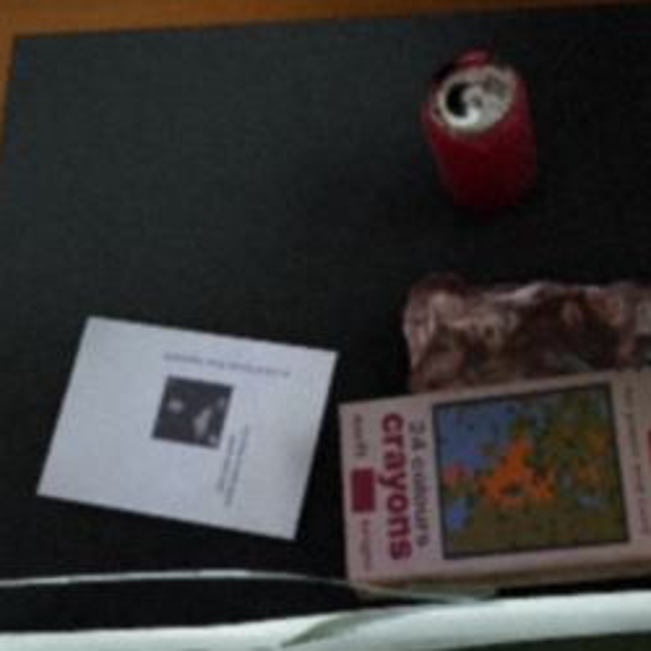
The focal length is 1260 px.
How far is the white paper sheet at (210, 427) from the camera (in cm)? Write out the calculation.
Actual size ~ 18.5 cm
Endpoints: (62, 401), (314, 446)
Size in the image = sqrt((314 - 62)**2 + (446 - 401)**2) = 256 px
Depth = focal length * actual size / size in the image = 1260 * 18.5 / 256 = 91.1 cm
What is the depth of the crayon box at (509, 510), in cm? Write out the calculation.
Actual size ~ 12.5 cm
Endpoints: (497, 385), (517, 585)
Size in the image = sqrt((517 - 497)**2 + (585 - 385)**2) = 201 px
Depth = focal length * actual size / size in the image = 1260 * 12.5 / 201 = 78.4 cm
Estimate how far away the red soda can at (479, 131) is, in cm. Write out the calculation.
Actual size ~ 6.6 cm
Endpoints: (429, 139), (530, 124)
Size in the image = sqrt((530 - 429)**2 + (139 - 124)**2) = 102 px
Depth = focal length * actual size / size in the image = 1260 * 6.6 / 102 = 81.5 cm
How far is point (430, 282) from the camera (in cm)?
81.5
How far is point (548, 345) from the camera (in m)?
0.79
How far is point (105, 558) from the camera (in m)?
0.85
